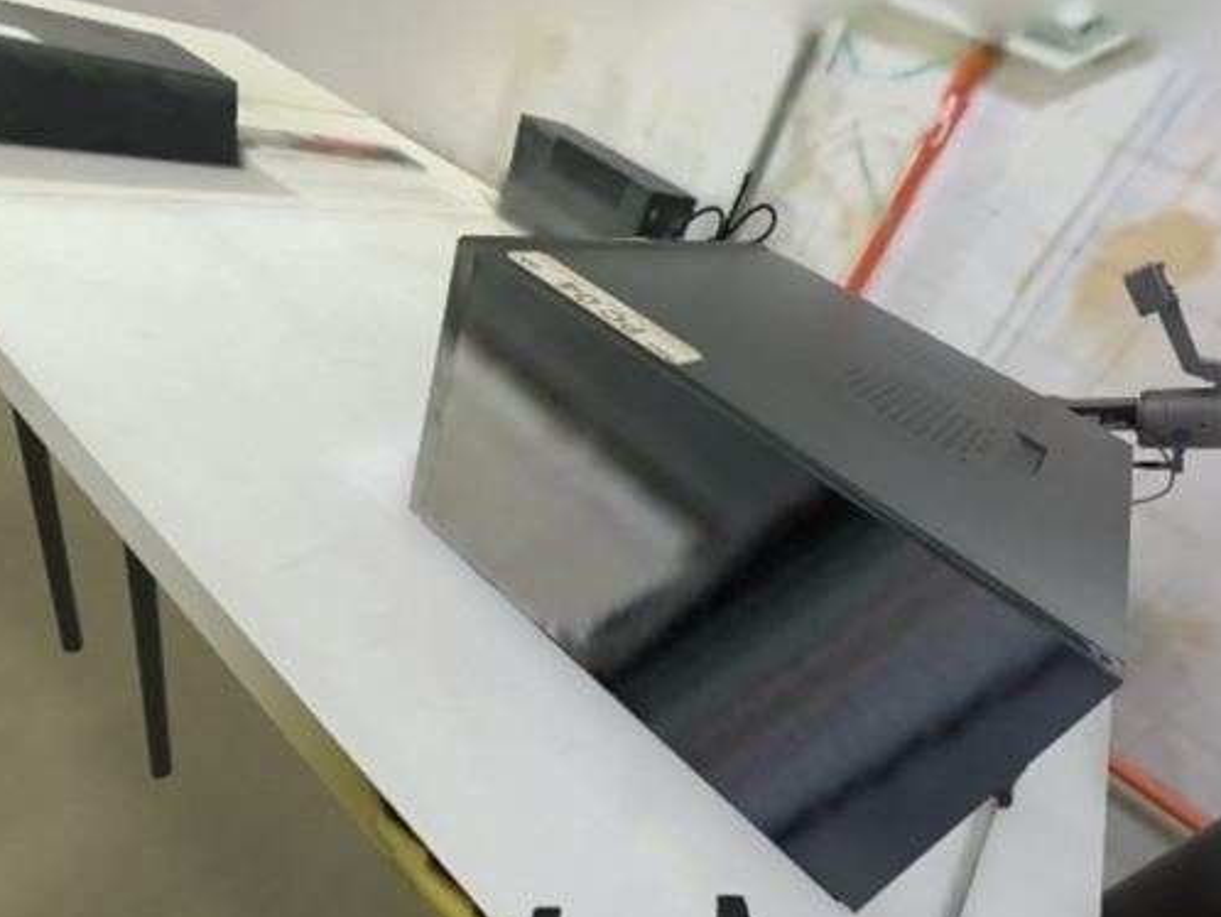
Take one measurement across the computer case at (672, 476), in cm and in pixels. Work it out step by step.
True span ≈ 33.9 cm
Edge pixels: (465, 235), (967, 818)
Span in the image = √((967 − 465)² + (818 − 235)²) = 769 px
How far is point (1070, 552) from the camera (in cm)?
28.4
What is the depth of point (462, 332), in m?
0.35
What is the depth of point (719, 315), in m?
0.38
